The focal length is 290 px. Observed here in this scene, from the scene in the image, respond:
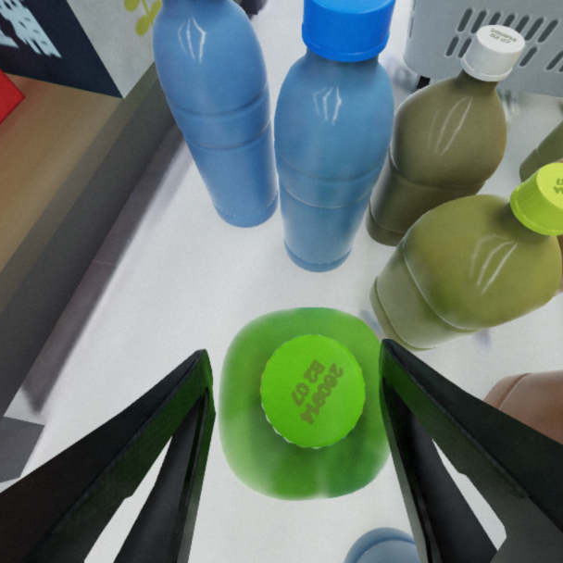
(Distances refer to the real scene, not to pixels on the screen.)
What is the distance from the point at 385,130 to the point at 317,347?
14.2cm

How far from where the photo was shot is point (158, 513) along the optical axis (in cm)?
7.8

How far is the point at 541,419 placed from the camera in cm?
18.5

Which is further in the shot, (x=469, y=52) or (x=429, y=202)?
(x=429, y=202)

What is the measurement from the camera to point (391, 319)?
259mm

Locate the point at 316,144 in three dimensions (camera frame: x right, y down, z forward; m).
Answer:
(0.021, -0.079, 0.162)

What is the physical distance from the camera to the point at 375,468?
12.9 cm

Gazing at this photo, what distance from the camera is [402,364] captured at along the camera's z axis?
79mm

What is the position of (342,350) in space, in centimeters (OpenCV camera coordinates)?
(1.9, 2.0, 8.7)

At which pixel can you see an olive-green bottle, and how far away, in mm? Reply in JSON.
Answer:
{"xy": [432, 290], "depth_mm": 179}

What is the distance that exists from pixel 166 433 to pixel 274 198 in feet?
0.971

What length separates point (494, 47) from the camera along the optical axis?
0.515ft

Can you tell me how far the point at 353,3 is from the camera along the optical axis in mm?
115

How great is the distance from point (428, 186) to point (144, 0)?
29.9 cm

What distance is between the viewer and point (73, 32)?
0.731ft

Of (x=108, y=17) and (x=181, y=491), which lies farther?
(x=108, y=17)

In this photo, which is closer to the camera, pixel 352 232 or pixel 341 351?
pixel 341 351

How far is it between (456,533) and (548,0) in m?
0.493
